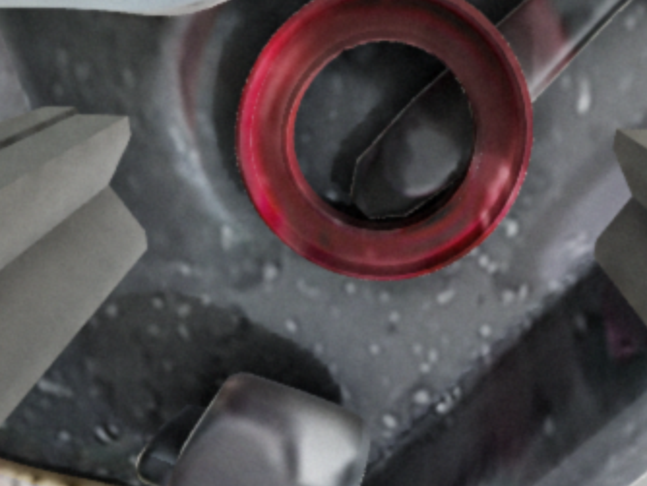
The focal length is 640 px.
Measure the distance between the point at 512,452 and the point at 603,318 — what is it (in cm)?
3.6

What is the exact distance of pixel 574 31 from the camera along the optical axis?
0.116m

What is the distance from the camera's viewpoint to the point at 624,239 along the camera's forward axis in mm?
93

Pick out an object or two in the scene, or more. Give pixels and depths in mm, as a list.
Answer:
- red plastic ring (465, 35): 116 mm

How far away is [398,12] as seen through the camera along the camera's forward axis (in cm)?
11.6

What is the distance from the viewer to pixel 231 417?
12.2cm

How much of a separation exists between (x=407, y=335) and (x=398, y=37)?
0.215ft

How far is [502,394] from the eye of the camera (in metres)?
0.145

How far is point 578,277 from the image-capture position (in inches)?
5.43

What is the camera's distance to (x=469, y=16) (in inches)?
4.42

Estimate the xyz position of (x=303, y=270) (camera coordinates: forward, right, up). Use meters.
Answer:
(0.143, -0.003, -0.006)

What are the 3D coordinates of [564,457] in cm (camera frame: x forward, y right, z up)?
(12.8, 5.2, -4.6)

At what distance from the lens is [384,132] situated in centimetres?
12.7
